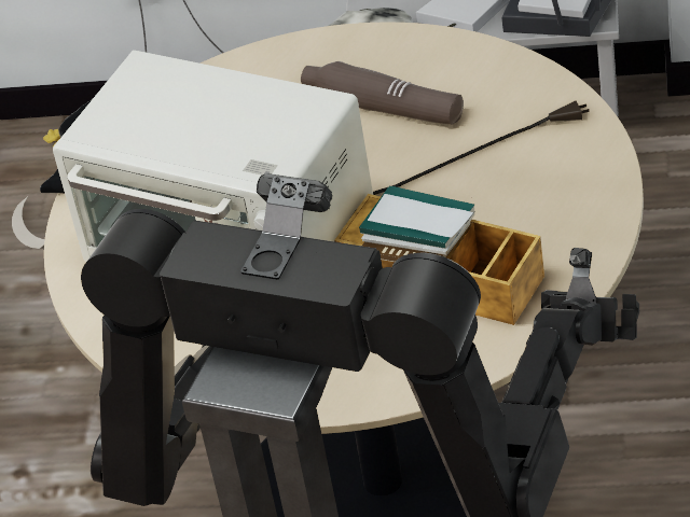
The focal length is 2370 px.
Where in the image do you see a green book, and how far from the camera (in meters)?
[422, 236], 3.734 meters

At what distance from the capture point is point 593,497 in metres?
4.436

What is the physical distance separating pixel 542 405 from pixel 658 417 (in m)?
1.309

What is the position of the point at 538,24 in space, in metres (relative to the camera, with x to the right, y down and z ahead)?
(0.389, -0.471, 4.763)

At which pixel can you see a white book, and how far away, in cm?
(387,240), 375.9 cm

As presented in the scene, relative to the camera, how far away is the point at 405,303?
9.582 feet

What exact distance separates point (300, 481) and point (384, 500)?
1392mm

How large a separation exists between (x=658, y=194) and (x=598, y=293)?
4.277ft

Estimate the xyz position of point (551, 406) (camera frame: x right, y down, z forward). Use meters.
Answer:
(0.289, 0.207, 3.316)

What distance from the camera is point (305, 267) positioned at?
2.987 metres

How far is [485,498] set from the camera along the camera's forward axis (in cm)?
316.1

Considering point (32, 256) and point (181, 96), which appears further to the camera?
point (32, 256)

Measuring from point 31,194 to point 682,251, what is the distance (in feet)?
4.799

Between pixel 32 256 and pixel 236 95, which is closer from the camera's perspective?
pixel 236 95

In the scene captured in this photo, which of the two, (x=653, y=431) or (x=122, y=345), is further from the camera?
(x=653, y=431)

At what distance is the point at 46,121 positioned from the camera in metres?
5.491

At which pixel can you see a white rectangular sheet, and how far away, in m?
[402,206], 3.791 m

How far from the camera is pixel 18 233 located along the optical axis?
17.054ft

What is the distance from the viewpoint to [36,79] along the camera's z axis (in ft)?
17.860

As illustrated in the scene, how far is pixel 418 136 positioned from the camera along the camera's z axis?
13.486ft
